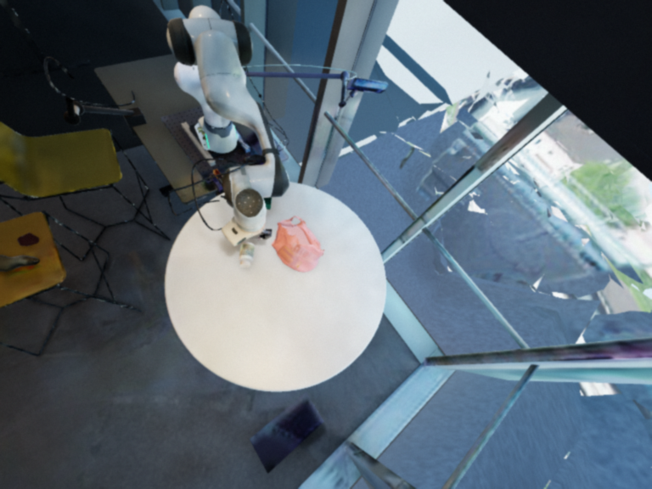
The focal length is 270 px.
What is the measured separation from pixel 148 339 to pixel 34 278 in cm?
79.8

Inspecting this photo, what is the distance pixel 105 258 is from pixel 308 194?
1.68m

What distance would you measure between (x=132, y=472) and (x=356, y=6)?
9.007 ft

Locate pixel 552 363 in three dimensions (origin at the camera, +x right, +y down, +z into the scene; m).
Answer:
(1.083, 0.571, 1.290)

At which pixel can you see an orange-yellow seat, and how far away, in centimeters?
(15, 282), 116.8 centimeters

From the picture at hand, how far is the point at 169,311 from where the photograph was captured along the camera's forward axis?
0.96m

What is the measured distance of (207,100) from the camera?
0.69 meters

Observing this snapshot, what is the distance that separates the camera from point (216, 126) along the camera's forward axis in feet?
3.87

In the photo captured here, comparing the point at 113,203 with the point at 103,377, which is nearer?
the point at 103,377

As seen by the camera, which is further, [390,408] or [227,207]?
[390,408]

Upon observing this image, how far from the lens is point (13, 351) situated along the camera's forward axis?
1.62 m

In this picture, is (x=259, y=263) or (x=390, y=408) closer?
(x=259, y=263)

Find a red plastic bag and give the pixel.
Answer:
(288, 236)

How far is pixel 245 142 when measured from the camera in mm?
1389

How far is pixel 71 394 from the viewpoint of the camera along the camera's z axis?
1.60m

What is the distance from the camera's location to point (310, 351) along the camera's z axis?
1.02 metres

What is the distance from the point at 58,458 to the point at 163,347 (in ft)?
2.29

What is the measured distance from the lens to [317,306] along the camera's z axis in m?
1.10

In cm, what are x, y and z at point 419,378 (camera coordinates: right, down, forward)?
(73.4, 104.6, 210.8)
